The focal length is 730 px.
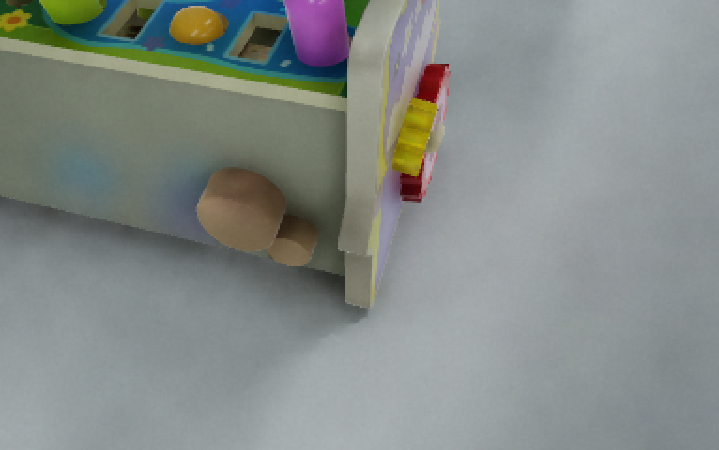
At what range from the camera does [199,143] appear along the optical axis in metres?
0.261

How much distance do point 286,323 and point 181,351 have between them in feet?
0.144

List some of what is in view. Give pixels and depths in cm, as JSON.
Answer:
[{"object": "colourful wooden peg toy", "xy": [203, 72], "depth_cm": 23.1}]

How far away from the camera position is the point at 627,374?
0.295 meters

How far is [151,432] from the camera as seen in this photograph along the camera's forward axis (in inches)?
10.92

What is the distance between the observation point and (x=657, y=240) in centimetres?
33.4

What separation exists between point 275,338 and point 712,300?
0.181 metres

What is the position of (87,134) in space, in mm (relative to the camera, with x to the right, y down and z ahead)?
(-106, -35, 274)

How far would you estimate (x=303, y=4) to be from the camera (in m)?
0.209

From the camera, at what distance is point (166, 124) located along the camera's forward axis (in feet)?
0.846

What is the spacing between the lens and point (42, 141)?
286 millimetres

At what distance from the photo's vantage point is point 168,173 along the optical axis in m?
0.280

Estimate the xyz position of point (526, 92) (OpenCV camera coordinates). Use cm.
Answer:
(8.9, -7.2, 39.4)
